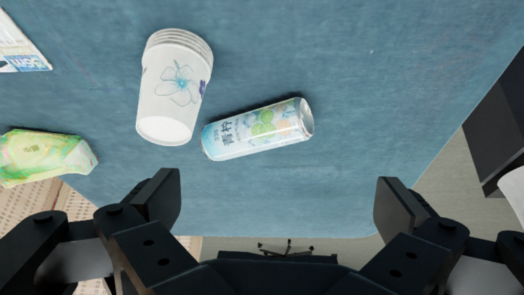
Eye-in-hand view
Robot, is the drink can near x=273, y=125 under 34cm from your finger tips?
Yes.
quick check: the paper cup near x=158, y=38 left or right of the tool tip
Left.
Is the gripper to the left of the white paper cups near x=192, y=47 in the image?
No.
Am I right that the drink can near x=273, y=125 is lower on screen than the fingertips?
No.
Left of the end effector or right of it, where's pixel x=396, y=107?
Right.
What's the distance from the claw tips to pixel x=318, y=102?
30.6cm.
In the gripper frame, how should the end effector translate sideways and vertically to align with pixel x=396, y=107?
Right: 15.6cm; down: 2.2cm.
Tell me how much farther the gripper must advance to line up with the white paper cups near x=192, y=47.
21.2cm.
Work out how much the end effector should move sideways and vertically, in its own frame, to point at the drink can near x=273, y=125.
Left: 0.5cm; down: 3.6cm.
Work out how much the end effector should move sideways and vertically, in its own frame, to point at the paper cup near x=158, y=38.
Left: 12.1cm; up: 6.5cm.
